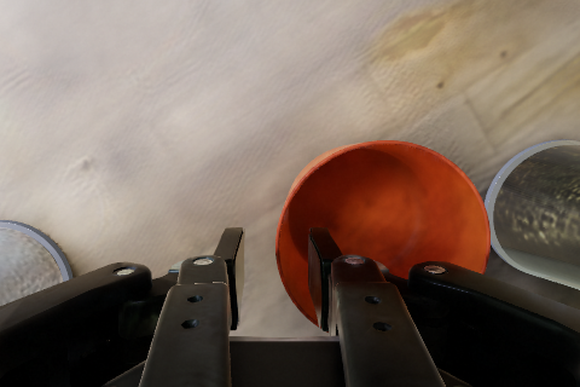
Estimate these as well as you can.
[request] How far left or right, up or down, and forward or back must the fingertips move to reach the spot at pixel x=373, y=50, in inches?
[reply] right by 1.7, up by 3.2 and forward by 1.5
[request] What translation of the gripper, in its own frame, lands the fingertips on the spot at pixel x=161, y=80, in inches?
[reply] left by 2.0, up by 2.7 and forward by 1.6
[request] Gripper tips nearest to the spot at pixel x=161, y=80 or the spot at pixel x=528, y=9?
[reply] spot at pixel x=161, y=80
